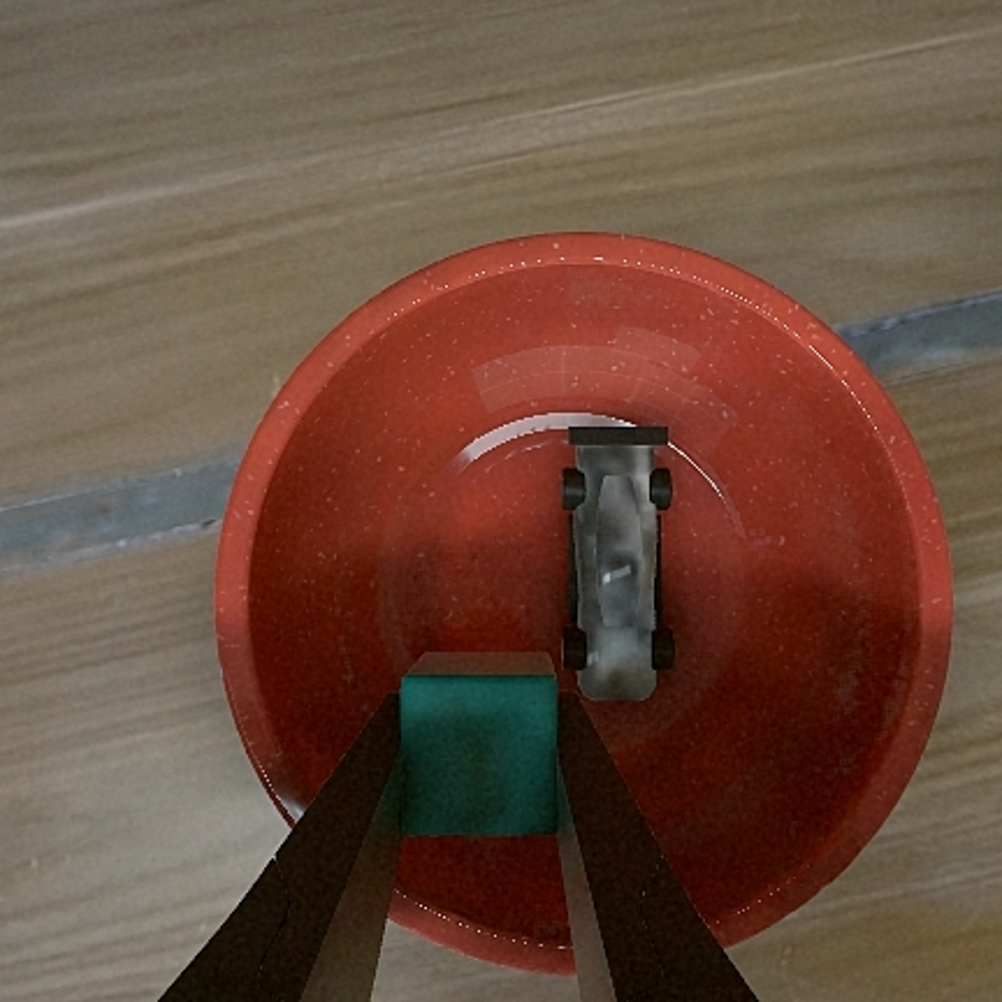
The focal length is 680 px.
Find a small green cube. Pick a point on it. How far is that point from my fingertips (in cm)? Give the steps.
Where the fingertips would meet: pixel (472, 710), depth ≈ 12.3 cm
Small green cube: pixel (506, 703), depth ≈ 10.9 cm
Forward = object depth - fingertip depth = 10.9 - 12.3 = -1.4 cm
Right of the fingertips ≈ 0.7 cm
Down from the fingertips ≈ -0.5 cm
Distance = √(forward² + right² + down²) = √((-1.4)² + 0.7² + (-0.5)²) = 1.6 cm
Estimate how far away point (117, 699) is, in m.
0.20
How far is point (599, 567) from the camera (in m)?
0.19
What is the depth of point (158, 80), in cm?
21.9
